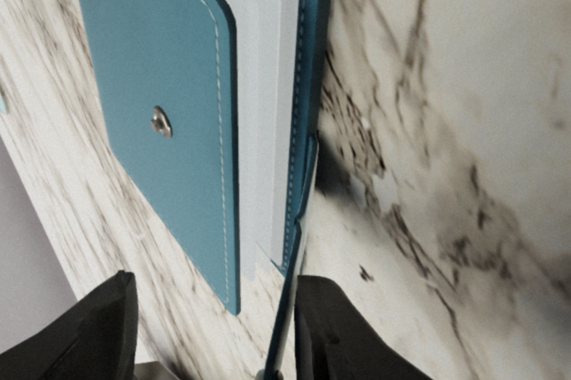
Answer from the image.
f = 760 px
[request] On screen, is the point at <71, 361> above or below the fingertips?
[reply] below
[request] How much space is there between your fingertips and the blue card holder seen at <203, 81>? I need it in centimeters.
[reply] 3.6
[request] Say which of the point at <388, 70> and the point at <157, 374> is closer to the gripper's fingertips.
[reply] point at <388, 70>
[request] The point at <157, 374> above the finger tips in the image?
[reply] no
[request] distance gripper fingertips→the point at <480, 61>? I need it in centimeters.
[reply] 6.0
